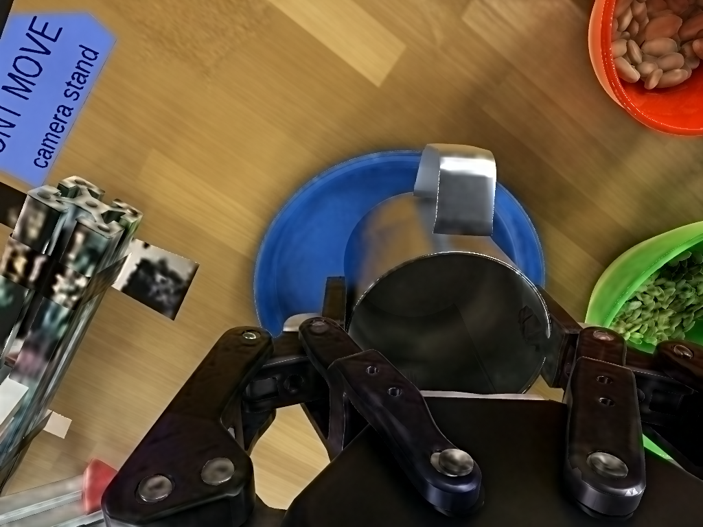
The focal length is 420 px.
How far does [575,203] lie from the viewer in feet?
0.877

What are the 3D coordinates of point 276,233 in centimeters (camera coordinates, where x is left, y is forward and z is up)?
(4.6, 25.8, 1.8)

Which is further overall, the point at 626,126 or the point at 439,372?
the point at 626,126

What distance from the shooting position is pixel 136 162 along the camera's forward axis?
25.5cm

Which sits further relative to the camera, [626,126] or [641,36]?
[626,126]

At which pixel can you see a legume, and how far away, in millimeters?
[629, 77], 222 millimeters

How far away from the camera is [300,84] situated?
0.784 ft

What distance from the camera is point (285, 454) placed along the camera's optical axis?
34.8cm

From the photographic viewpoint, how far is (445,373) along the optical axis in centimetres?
17.8

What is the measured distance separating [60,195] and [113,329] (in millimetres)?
103

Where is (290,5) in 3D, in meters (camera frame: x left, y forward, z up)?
(0.032, 0.224, 0.138)

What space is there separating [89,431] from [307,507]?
0.348 m

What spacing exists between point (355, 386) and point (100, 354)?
0.289 metres

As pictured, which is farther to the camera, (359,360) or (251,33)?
(251,33)

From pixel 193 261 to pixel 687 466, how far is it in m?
0.263

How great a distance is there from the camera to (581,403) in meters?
0.086

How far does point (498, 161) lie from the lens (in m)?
0.257

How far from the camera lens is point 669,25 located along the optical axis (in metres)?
0.222
